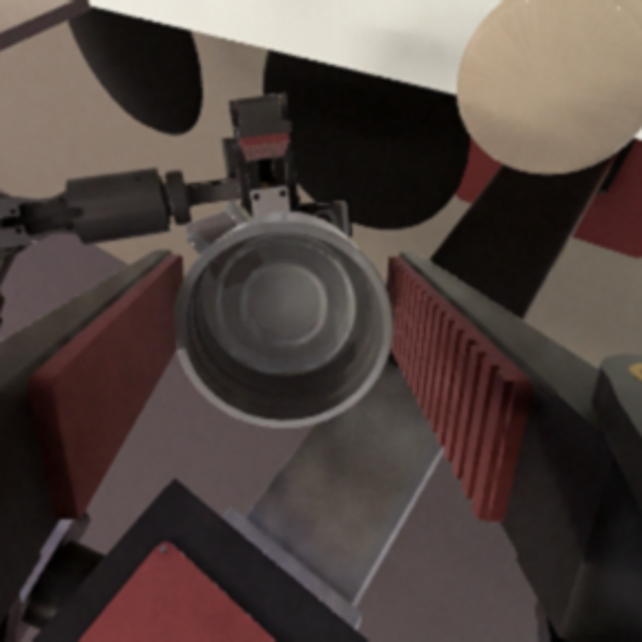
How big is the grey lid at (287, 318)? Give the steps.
Actual size: about 5.2 cm
Endpoints: (176, 302), (392, 333)
Size in pixels = sqrt((392 - 176)^2 + (333 - 302)^2) = 218 px
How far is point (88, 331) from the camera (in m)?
0.068
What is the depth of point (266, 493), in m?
0.514
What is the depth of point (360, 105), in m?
0.760
